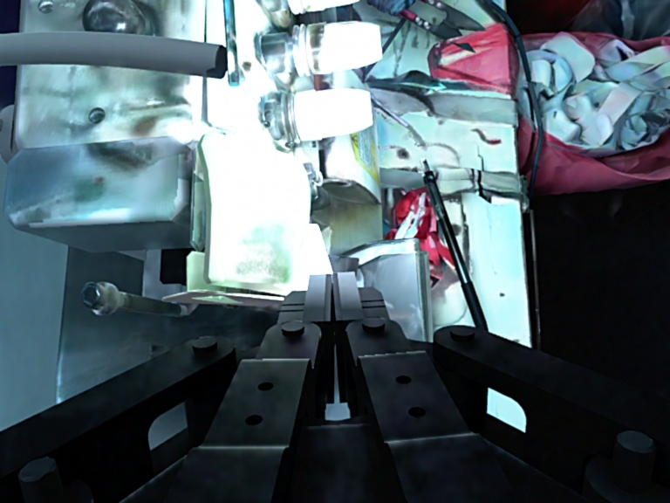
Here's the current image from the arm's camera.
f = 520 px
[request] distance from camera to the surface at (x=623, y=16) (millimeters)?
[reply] roughly 672 millimeters
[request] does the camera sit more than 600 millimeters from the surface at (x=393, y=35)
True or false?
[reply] false
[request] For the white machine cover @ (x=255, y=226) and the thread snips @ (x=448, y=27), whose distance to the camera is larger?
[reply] the thread snips
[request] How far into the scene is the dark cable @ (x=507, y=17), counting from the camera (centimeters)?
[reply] roughly 40.8 centimeters
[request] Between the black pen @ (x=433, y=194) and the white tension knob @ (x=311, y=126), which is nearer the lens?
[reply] the white tension knob
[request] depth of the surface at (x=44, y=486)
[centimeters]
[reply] roughly 7.4 centimeters
